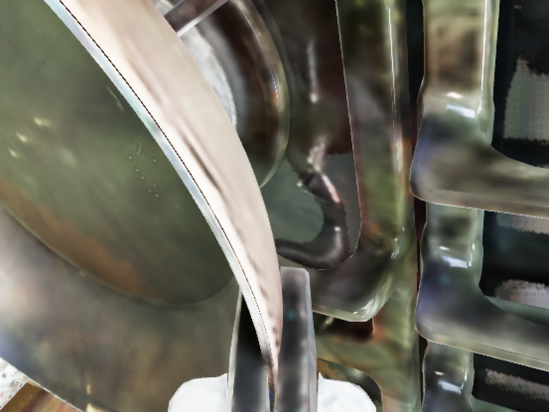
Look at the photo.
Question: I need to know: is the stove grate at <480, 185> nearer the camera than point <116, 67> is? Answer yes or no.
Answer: no

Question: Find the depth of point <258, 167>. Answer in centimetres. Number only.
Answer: 20.5

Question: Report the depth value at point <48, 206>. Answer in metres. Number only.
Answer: 0.193

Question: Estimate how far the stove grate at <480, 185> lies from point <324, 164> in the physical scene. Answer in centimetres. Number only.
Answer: 9.2

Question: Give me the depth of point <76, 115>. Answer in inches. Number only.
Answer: 5.8

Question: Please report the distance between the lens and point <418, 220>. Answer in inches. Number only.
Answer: 7.6

